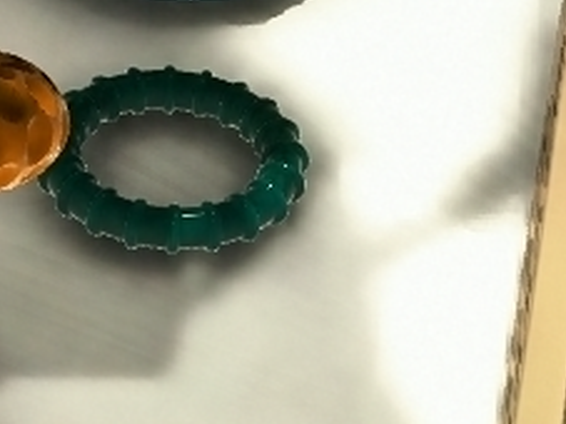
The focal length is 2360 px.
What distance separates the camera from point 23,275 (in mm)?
521

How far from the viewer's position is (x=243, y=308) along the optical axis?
52.0cm

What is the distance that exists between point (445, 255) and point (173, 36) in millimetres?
103

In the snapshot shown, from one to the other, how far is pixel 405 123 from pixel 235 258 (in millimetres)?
69

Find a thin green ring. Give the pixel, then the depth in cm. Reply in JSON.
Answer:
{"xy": [108, 93], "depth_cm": 56.0}

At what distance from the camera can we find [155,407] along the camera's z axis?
0.493 metres

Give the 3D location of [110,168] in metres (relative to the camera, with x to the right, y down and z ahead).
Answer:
(-0.040, -0.010, 0.554)

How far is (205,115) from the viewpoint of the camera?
57.4 centimetres

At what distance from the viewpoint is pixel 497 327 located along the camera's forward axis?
0.523 metres

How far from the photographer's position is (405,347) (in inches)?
20.27

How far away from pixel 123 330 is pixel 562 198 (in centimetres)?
10.1

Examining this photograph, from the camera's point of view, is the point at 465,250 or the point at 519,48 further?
the point at 519,48

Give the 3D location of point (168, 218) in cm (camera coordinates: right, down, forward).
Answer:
(-2.6, 0.1, 52.4)

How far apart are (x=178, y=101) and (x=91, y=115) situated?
23 mm

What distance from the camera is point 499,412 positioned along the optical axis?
1.646 feet

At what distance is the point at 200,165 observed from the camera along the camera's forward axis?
1.832 ft

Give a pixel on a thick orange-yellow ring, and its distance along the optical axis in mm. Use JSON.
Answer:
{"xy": [3, 120], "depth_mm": 426}

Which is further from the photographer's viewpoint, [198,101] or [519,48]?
[519,48]
